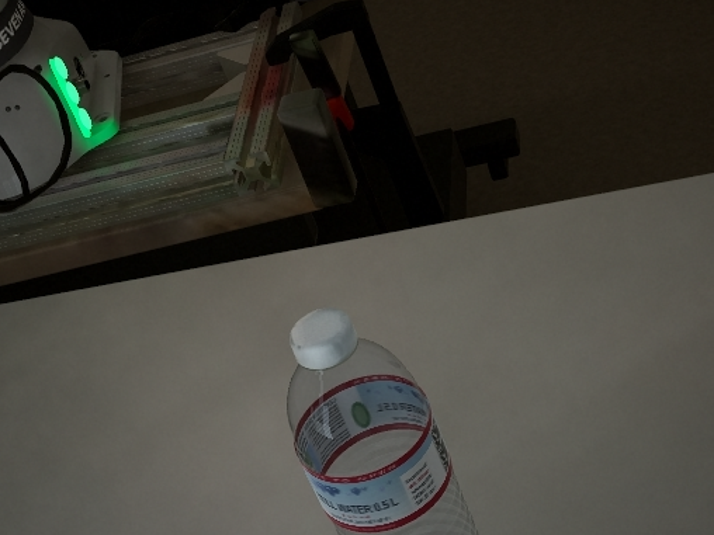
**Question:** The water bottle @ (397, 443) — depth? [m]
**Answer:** 0.61

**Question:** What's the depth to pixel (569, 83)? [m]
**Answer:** 2.51

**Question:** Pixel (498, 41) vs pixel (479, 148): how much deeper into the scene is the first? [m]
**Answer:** 0.41

